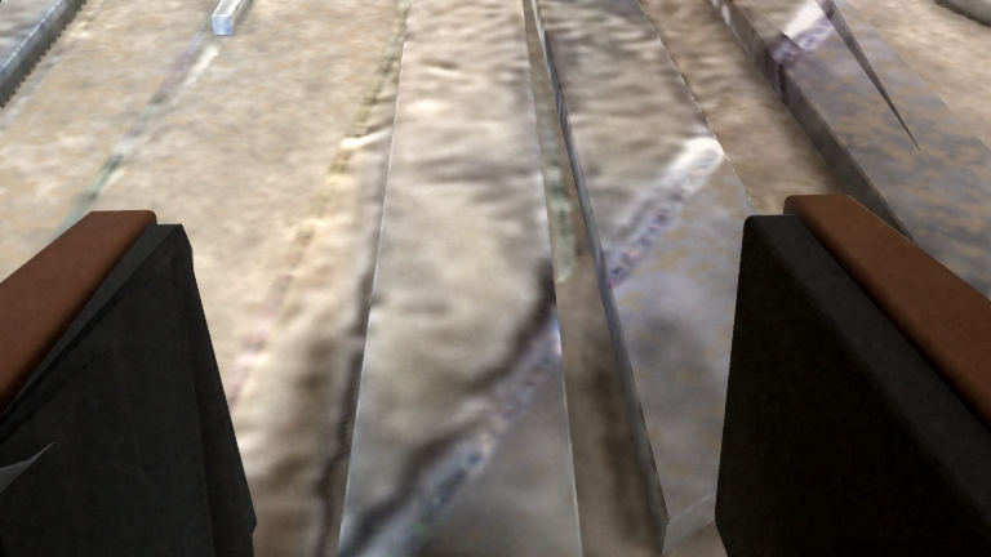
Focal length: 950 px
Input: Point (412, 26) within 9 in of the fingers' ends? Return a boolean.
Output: true
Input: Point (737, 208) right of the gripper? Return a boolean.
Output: true
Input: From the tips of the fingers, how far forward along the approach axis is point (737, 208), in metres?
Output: Point (737, 208): 0.082 m.
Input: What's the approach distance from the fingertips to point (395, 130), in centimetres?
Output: 10.7 cm ahead.
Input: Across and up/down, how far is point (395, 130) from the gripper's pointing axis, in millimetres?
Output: You'd move 14 mm to the left and 11 mm down.
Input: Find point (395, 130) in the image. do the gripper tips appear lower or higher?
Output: The gripper tips are lower in the image.
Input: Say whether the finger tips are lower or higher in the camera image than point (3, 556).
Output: The finger tips are higher in the camera image.
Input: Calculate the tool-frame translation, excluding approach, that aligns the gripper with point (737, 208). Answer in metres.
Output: Aligning the claw with point (737, 208) in the gripper frame takes 0.042 m to the right and 0.017 m down.
